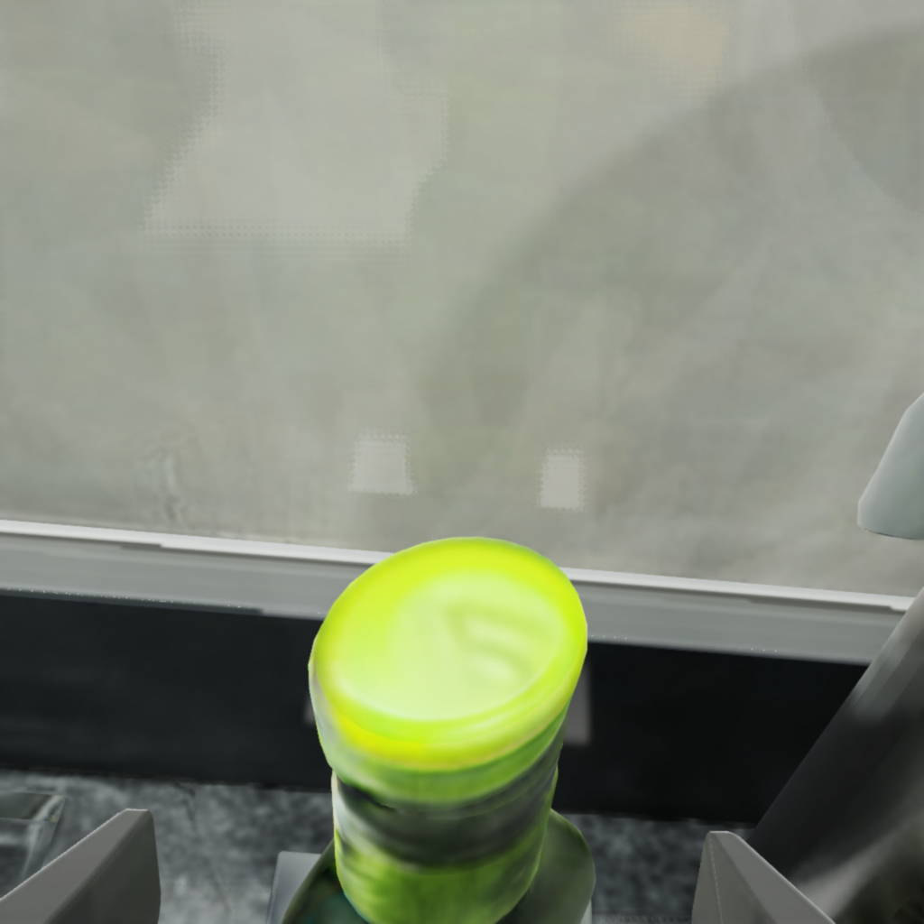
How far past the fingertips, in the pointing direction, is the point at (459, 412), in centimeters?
About 13.2 cm along the axis.
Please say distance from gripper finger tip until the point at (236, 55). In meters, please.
Estimated at 0.134 m.
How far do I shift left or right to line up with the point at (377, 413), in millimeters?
17 mm to the left.
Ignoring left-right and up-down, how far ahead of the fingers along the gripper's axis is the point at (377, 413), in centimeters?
Estimated 13.4 cm.
